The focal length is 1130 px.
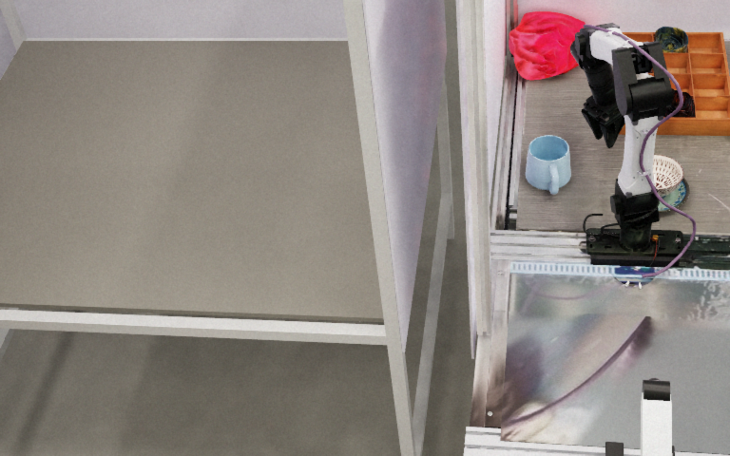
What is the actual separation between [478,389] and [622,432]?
0.286 metres

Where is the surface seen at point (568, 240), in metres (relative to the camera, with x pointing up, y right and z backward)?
(-0.028, 0.441, -2.452)

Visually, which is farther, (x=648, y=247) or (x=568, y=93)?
(x=568, y=93)

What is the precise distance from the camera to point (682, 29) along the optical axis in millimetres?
2935

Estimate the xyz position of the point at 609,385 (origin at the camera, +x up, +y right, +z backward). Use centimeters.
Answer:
(-30.1, 46.9, -217.0)

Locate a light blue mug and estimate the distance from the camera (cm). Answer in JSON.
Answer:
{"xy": [548, 164], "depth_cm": 252.0}

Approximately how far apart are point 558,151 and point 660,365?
61.5cm

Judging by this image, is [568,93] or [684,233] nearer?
[684,233]

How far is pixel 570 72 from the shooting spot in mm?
2874

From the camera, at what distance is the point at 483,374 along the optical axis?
2229mm

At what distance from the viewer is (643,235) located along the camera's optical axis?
234.5 centimetres

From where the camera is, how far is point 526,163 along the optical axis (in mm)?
2645

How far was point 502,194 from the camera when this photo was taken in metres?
2.641

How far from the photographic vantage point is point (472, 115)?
1.891m

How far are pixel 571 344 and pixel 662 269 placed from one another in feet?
0.859

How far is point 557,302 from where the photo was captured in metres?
2.330

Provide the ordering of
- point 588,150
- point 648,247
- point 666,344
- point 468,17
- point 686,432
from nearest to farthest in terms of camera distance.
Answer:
point 468,17 → point 686,432 → point 666,344 → point 648,247 → point 588,150

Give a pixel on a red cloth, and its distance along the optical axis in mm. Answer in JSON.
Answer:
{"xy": [532, 39], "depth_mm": 2905}

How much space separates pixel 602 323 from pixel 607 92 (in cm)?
50.4
